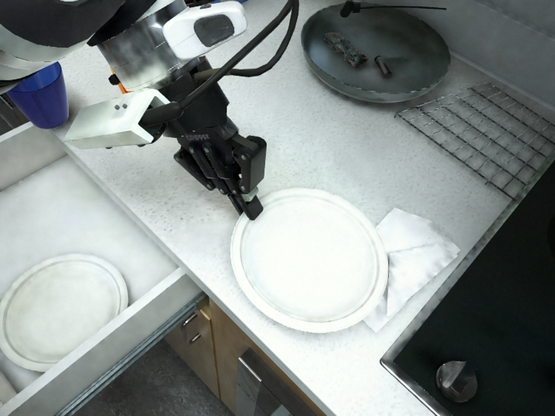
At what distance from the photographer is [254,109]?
686 mm

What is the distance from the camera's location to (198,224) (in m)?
0.556

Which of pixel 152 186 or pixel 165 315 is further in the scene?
pixel 165 315

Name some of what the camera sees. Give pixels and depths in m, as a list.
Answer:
- hob knob [460, 383]: 0.435 m
- white round plate [299, 257]: 0.496 m

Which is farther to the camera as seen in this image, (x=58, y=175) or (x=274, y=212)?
(x=58, y=175)

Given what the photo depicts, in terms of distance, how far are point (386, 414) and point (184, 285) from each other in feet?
1.015

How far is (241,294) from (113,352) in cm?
20.8

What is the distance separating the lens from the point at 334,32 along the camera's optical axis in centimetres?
78.3

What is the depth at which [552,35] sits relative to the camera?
27.18 inches

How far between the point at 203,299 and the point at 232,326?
7.5 cm

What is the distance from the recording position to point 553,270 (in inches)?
21.76

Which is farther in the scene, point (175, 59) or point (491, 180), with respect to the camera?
point (491, 180)

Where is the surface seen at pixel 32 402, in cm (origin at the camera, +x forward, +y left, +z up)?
(49.8, 27.9, -22.1)

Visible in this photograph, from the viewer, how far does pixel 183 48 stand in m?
0.368

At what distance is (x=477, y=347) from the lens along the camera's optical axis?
486 mm

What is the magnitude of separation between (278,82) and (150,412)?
0.988m

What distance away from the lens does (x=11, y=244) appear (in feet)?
2.283

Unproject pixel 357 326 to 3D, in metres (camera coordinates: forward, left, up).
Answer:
(0.494, -0.090, -0.134)
